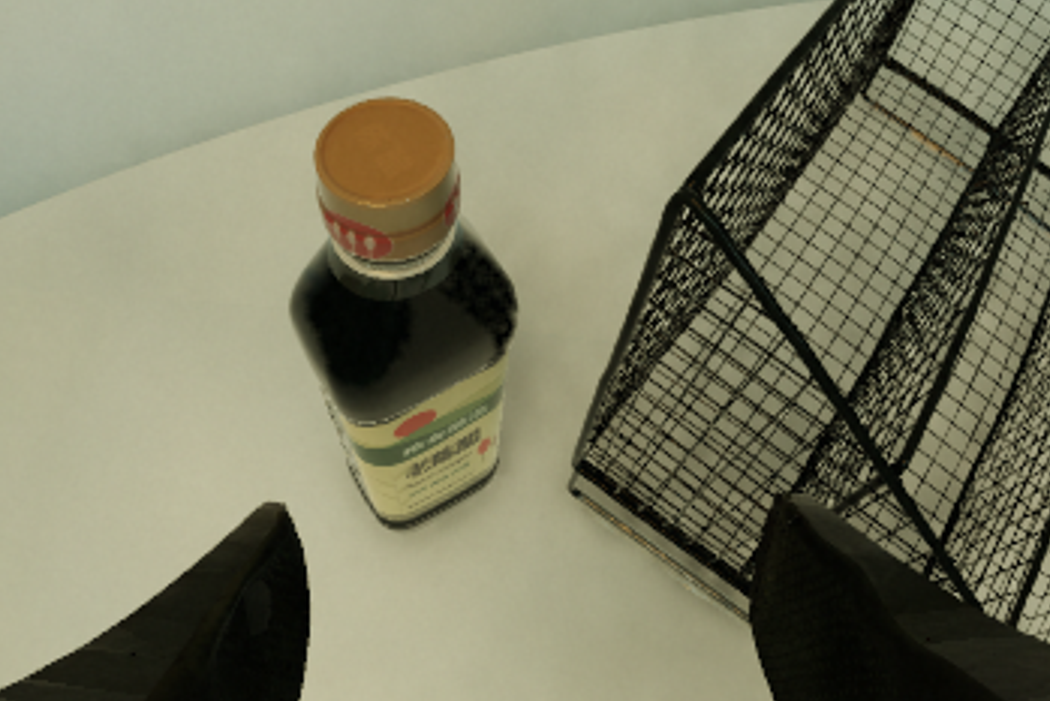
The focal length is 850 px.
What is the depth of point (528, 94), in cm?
49.9
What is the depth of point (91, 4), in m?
0.356
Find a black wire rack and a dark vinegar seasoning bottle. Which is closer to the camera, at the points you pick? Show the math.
Black wire rack: at (783, 79), depth ≈ 20.1 cm
Dark vinegar seasoning bottle: at (392, 191), depth ≈ 17.8 cm
Compare the depths: 17.8 < 20.1
Answer: dark vinegar seasoning bottle
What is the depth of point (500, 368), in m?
0.276
